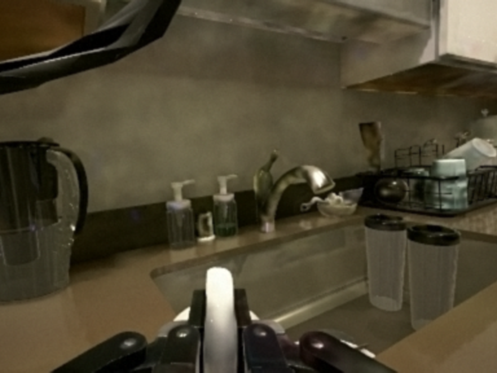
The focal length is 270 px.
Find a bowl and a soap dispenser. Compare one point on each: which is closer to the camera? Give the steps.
Bowl: at (335, 209), depth: about 84.0 cm
Soap dispenser: at (181, 214), depth: about 65.2 cm
Comparison: 65.2 < 84.0
Closer: soap dispenser
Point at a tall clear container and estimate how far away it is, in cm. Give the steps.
Location: (381, 272)
Edge pixels: (385, 214), (385, 309)
Apparent size = 309 - 214 = 95 px
Real size: about 25.4 cm
Distance from the camera = focal length * real size / apparent size = 270 * 25.4 / 95 = 72.2 cm
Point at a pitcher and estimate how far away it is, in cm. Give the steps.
Location: (7, 201)
Edge pixels: (9, 147), (19, 301)
Apparent size = sqrt((19 - 9)^2 + (301 - 147)^2) = 154 px
Real size: about 25.4 cm
Distance from the camera = focal length * real size / apparent size = 270 * 25.4 / 154 = 44.5 cm
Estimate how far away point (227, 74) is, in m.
0.79
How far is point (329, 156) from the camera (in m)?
1.00
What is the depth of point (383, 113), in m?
1.12
